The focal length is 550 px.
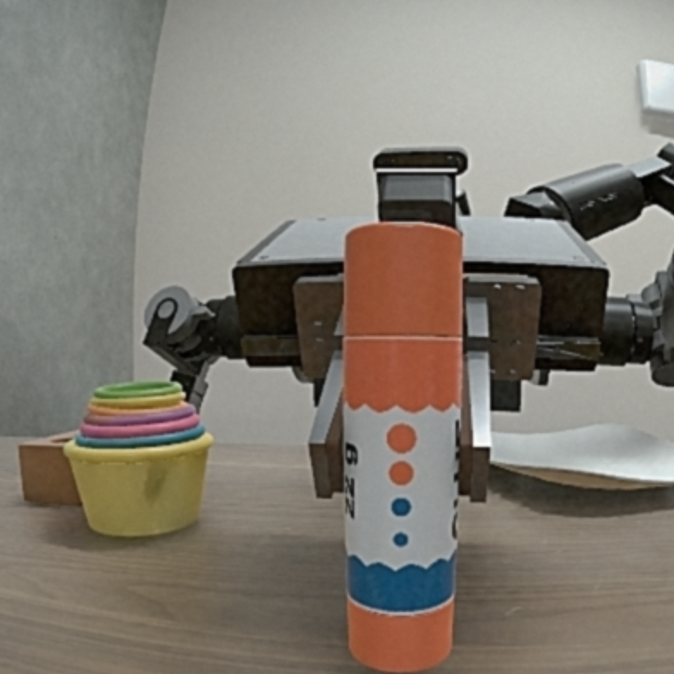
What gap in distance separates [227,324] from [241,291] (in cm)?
74.3

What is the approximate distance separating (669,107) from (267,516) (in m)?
1.566

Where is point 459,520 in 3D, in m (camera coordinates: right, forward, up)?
(0.068, 0.285, -0.101)

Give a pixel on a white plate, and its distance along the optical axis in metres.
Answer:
[582,458], 0.437 metres

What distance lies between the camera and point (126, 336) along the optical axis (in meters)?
1.546

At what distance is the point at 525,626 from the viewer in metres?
0.157

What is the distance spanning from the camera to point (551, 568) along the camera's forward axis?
20.7 cm

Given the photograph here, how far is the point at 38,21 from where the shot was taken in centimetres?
105.2

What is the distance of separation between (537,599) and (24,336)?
1.230 metres

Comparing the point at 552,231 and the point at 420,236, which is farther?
the point at 552,231

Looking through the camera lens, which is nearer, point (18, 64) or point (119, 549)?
point (119, 549)

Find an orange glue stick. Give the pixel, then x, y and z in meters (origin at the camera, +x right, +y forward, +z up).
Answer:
(418, 382), at (0.017, 0.112, -0.009)

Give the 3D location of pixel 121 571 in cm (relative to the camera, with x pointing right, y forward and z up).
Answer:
(-9.8, 21.1, -9.8)

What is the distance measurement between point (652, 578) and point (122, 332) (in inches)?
60.98

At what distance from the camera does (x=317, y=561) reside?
22.7cm

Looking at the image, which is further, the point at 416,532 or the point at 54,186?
the point at 54,186

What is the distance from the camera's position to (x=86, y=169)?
1330mm

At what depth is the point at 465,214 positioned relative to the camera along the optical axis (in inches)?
14.72

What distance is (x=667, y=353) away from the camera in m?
0.722

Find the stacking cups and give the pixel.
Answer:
[136,494]
